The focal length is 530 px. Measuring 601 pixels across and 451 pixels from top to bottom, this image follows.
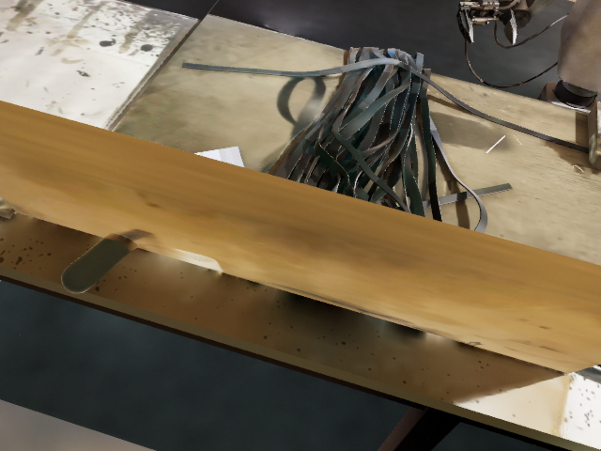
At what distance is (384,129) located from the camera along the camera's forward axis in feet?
3.480

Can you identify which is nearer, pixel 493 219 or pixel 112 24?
pixel 493 219

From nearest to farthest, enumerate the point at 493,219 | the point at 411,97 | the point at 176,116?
the point at 493,219 → the point at 176,116 → the point at 411,97

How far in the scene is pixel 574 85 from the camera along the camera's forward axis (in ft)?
4.121

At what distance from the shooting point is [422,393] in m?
0.761

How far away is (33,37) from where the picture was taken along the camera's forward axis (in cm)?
118.2

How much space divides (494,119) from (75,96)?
0.877m

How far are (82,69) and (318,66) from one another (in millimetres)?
513

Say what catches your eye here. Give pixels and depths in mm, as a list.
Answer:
- long black strap (484, 223): 915 mm

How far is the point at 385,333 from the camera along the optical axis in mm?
816

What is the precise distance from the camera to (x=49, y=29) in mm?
1206

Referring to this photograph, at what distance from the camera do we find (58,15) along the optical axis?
1245mm

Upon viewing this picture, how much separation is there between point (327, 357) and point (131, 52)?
82.5 cm

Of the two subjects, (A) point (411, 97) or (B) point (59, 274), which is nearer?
(B) point (59, 274)

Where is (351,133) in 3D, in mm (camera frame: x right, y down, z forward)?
(97, -174, 1010)

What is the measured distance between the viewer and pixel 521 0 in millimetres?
1200

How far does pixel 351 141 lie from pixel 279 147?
14.0cm

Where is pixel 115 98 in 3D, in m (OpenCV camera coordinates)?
(-0.379, -0.260, 1.085)
